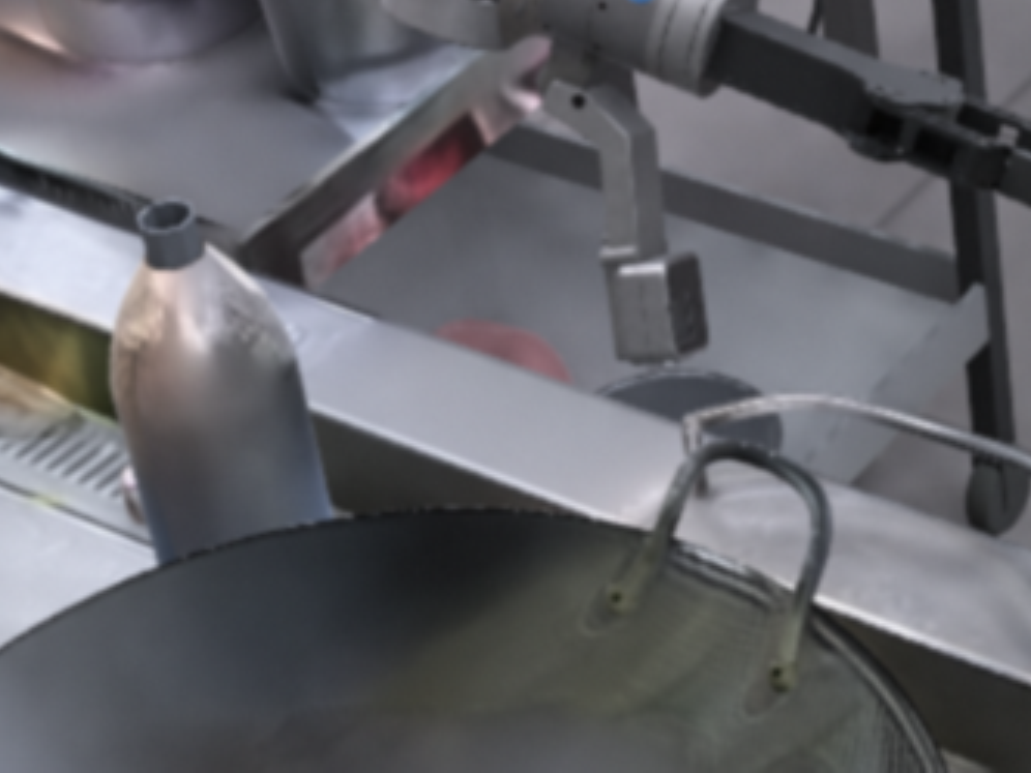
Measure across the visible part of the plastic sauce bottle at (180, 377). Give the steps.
Physical size ≈ 8.7 cm
Opposite edges: (112, 396), (294, 347)
Size in pixels = √((294 − 112)² + (396 − 347)²) = 188 px
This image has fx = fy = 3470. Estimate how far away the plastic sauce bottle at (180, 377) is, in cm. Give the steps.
Distance = focal length × physical size / size in pixels = 3470 × 8.7 / 188 = 160.6 cm
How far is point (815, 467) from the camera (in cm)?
256.6
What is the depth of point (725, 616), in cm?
148.0
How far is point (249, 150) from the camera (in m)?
2.129
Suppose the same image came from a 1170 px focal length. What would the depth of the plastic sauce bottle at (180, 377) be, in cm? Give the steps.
Distance = focal length × physical size / size in pixels = 1170 × 8.7 / 188 = 54.1 cm
